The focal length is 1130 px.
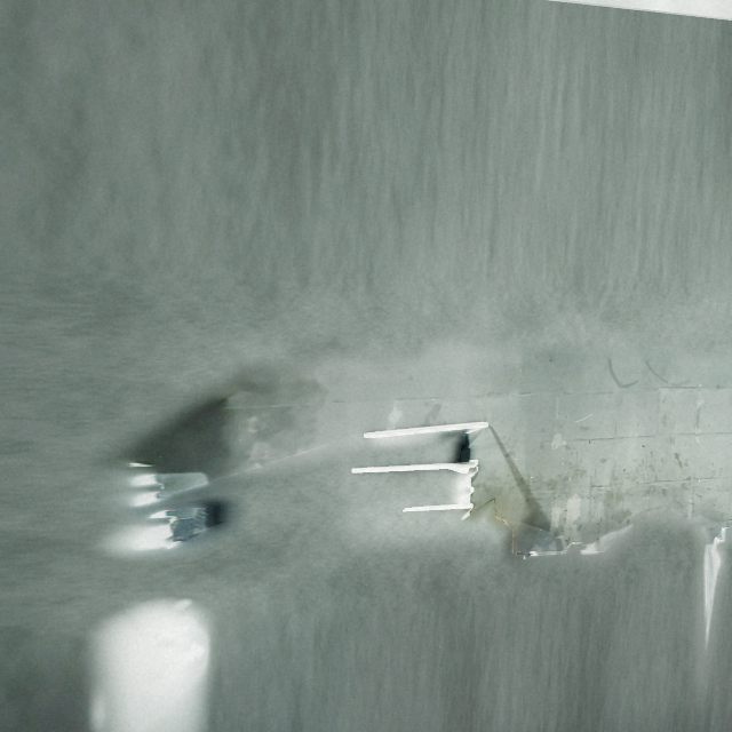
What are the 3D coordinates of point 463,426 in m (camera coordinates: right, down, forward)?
(0.344, 0.211, 3.968)

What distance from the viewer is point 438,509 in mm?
4012

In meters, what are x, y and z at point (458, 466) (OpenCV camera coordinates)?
(0.326, 0.355, 3.995)

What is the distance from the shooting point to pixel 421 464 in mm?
3967

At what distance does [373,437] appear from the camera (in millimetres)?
3862

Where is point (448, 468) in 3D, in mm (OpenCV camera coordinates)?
(293, 362, 3986)

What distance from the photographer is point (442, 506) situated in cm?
401.5

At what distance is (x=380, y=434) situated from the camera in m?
3.87

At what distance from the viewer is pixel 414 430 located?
3909 millimetres

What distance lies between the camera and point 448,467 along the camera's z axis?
3.98 m

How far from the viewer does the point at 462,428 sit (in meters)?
3.97

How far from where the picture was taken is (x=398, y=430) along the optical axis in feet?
12.84
